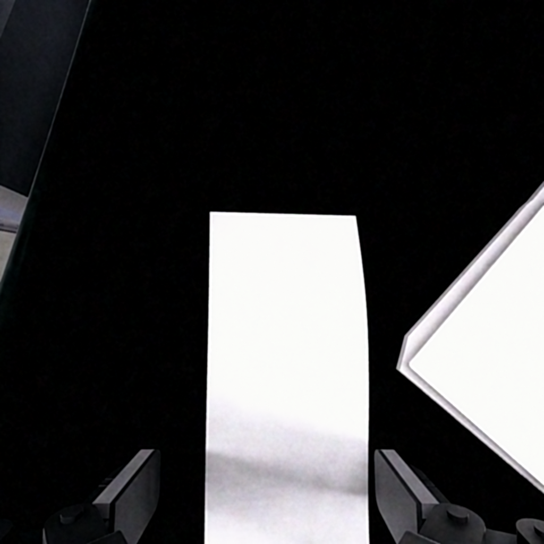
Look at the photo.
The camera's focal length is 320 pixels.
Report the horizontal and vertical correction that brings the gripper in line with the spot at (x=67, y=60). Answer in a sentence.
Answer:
In the wrist camera view, aligning the jaws with the spot at (x=67, y=60) takes a move of 12.6 centimetres to the left and 21.9 centimetres up.
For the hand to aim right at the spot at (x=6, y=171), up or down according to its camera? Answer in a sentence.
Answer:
To aim directly at the spot at (x=6, y=171), the end effector must shift, in its own camera frame, up.
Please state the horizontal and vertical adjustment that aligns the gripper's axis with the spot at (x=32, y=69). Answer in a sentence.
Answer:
To point right at the spot at (x=32, y=69), I need to shift 13.2 centimetres to the left and 19.8 centimetres up.
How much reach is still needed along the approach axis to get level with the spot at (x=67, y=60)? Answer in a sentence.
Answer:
To be level with the spot at (x=67, y=60), the gripper must still advance 4.4 centimetres.
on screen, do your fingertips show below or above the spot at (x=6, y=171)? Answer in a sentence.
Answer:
In the picture, the fingertips are below the spot at (x=6, y=171).
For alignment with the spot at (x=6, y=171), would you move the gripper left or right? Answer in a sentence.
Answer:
For alignment with the spot at (x=6, y=171), the direction of travel is left.
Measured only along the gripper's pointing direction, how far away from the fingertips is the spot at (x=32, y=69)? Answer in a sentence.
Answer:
The fingertips would draw even with the spot at (x=32, y=69) after a forward move of 2.5 centimetres.
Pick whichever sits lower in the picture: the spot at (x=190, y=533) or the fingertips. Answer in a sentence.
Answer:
The spot at (x=190, y=533) is lower in the picture.
